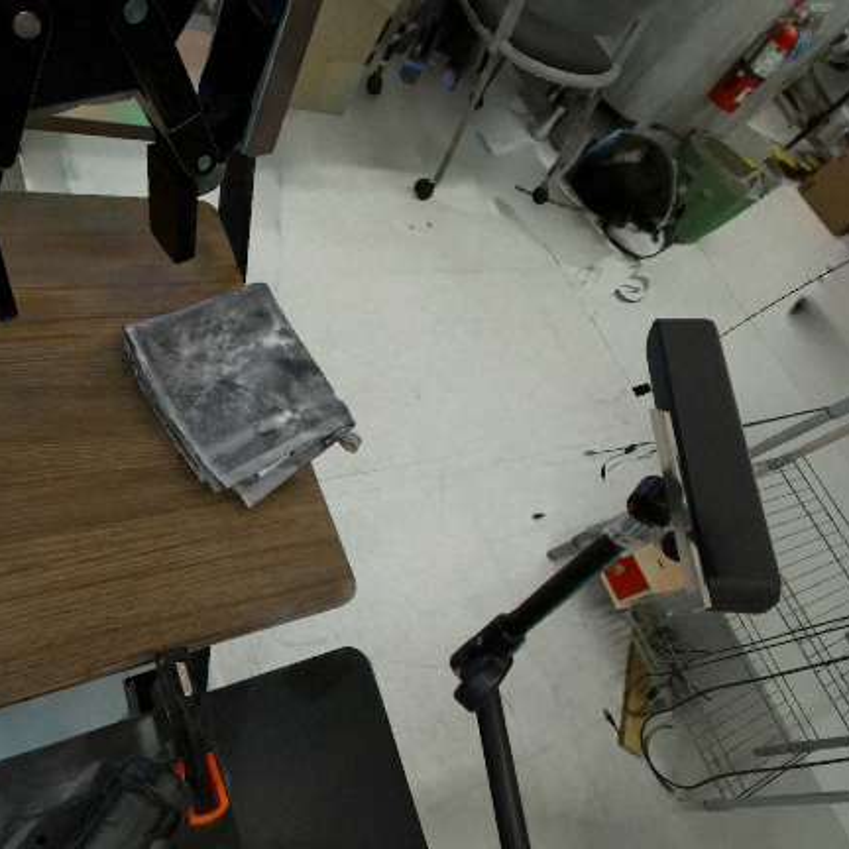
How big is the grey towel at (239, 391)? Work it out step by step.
Actual size ~ 17.7 cm
Edges: (187, 306), (291, 475)
Size in pixels = sqrt((291 - 187)**2 + (475 - 306)**2) = 198 px
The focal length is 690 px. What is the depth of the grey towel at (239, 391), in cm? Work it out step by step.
Depth = focal length * actual size / size in pixels = 690 * 17.7 / 198 = 61.7 cm
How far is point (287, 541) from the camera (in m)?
0.58
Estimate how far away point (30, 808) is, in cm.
41.7
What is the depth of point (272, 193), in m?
1.88
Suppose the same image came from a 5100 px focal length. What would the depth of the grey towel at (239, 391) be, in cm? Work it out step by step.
Depth = focal length * actual size / size in pixels = 5100 * 17.7 / 198 = 455.9 cm
